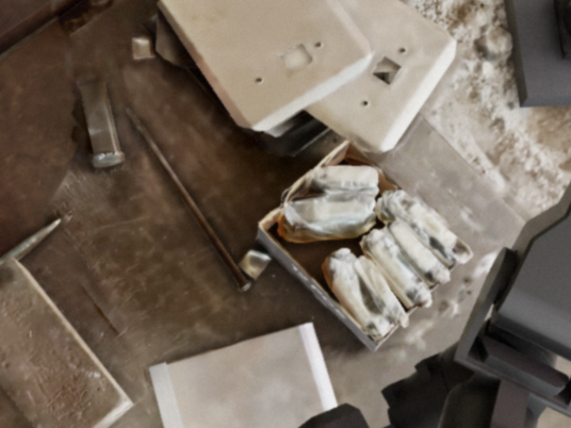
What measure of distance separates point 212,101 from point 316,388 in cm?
28.4

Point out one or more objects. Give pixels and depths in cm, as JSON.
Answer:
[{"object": "cover plate", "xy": [393, 30], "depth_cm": 90.1}, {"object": "plastic wrapped packet", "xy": [353, 174], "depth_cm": 84.4}, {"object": "rectangular block", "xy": [4, 324], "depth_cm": 79.3}]

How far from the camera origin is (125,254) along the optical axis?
0.876 m

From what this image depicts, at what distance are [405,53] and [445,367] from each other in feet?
1.178

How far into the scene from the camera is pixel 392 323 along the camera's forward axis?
0.817m

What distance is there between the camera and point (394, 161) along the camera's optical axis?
35.80 inches

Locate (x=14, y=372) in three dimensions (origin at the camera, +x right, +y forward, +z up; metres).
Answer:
(-0.217, 0.784, -0.126)

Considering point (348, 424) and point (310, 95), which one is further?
point (310, 95)

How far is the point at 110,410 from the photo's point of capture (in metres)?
0.780

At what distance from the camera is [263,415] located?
33.21 inches

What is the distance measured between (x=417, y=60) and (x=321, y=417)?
1.261ft

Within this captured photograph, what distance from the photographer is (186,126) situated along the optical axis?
35.77 inches

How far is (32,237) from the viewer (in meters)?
0.867

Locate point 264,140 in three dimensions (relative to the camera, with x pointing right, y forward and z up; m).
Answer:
(-0.019, 0.891, 0.069)

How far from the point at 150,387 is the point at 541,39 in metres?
0.503

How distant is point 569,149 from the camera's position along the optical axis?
3.139ft
